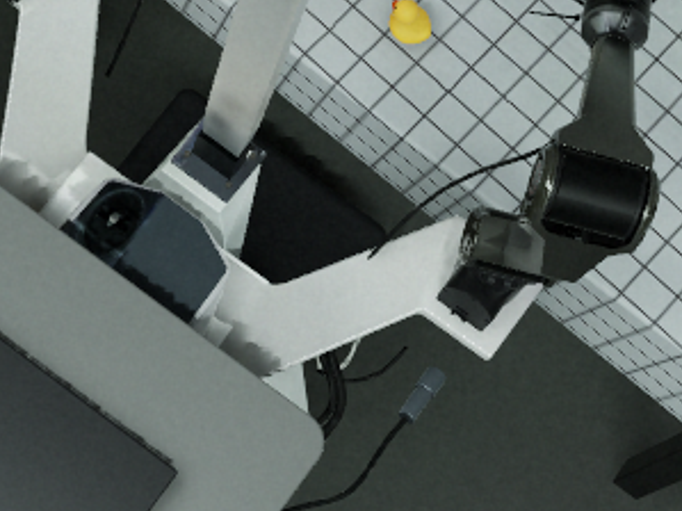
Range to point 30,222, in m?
1.75m

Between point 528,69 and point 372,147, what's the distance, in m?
0.19m

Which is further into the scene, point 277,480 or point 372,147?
Point 372,147

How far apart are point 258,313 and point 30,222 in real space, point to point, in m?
0.28m

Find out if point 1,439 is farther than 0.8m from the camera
Yes

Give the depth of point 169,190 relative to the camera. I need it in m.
1.88m

